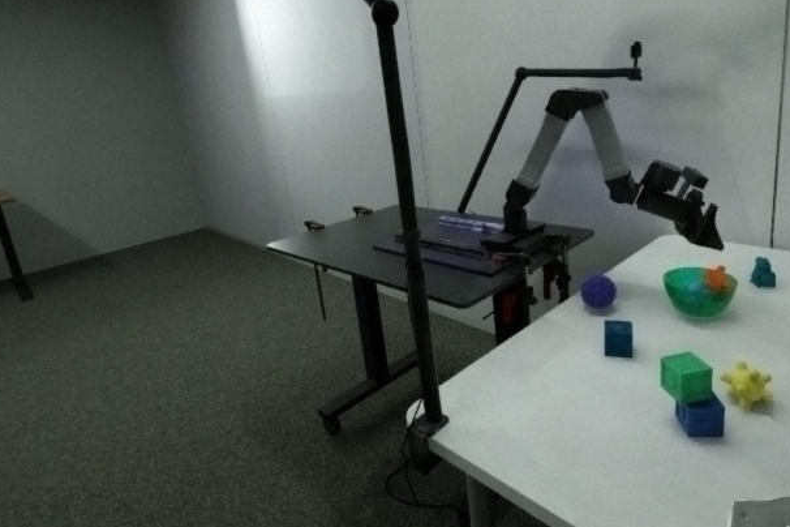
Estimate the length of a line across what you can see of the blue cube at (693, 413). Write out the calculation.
True span ≈ 7.8 cm
Edges: (675, 413), (724, 413)
Span in the image = 724 - 675 = 49 px
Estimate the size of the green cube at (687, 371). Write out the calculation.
True span ≈ 7.8 cm
Edges: (687, 352), (687, 402)
Span in the image = 402 - 352 = 50 px
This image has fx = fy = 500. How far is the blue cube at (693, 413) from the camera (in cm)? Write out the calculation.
Depth = focal length * true span / span in the image = 500 * 7.8 / 49 = 79.6 cm
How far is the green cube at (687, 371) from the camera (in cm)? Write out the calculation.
Depth = focal length * true span / span in the image = 500 * 7.8 / 50 = 78.0 cm
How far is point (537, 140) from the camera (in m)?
1.242
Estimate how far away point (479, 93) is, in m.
2.132
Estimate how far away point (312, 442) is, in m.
1.789
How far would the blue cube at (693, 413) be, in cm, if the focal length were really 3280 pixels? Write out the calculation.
Depth = focal length * true span / span in the image = 3280 * 7.8 / 49 = 522.1 cm
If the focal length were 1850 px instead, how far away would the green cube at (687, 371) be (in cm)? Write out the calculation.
Depth = focal length * true span / span in the image = 1850 * 7.8 / 50 = 288.6 cm
